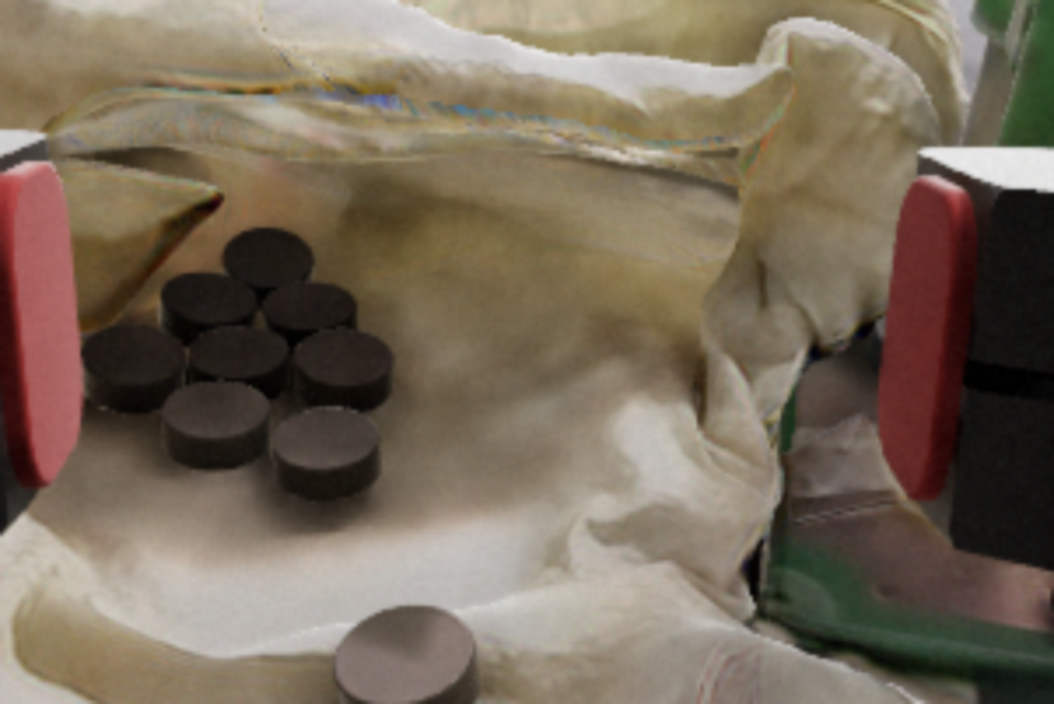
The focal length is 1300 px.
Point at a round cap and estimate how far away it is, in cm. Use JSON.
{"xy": [432, 684], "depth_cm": 29.3}
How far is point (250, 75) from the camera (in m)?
0.35
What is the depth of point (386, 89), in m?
0.36
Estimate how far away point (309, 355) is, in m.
0.44
